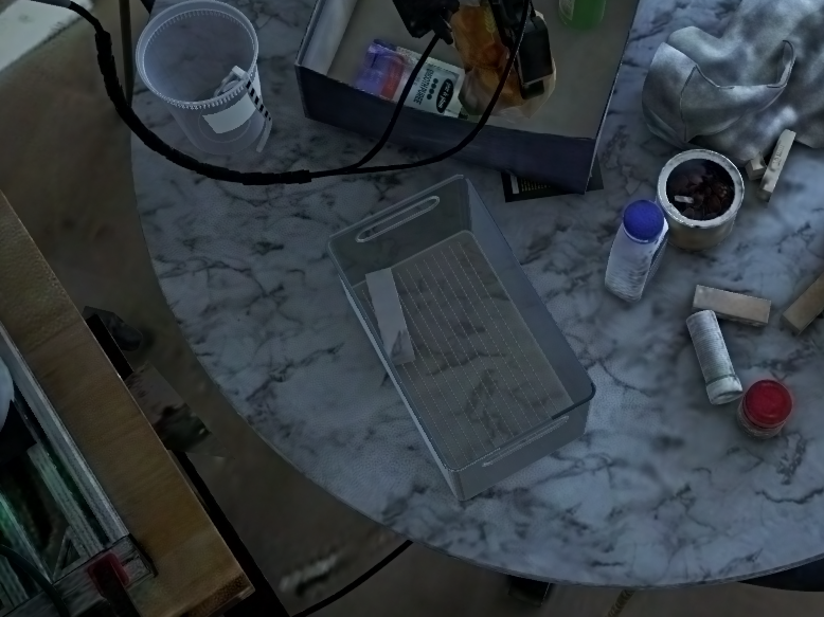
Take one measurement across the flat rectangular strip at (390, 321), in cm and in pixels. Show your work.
True size ≈ 9.8 cm
Edge pixels: (377, 271), (402, 363)
Size in pixels = √((402 − 377)² + (363 − 271)²) = 95 px
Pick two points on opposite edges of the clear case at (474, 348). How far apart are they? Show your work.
True size ≈ 27.3 cm
Edge pixels: (395, 204), (536, 461)
Size in pixels = √((536 − 395)² + (461 − 204)²) = 293 px
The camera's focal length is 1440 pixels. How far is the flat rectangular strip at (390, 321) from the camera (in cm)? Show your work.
Distance from the camera = focal length × true size ÷ size in pixels = 1440 × 9.8 ÷ 95 = 148.5 cm
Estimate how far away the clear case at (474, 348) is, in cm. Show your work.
Distance from the camera = focal length × true size ÷ size in pixels = 1440 × 27.3 ÷ 293 = 134.2 cm
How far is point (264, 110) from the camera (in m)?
1.420
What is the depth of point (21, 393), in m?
1.382
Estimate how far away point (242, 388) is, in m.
1.396
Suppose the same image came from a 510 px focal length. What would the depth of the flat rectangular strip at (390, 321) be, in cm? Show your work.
Distance from the camera = focal length × true size ÷ size in pixels = 510 × 9.8 ÷ 95 = 52.6 cm
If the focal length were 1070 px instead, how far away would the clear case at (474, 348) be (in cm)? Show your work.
Distance from the camera = focal length × true size ÷ size in pixels = 1070 × 27.3 ÷ 293 = 99.7 cm
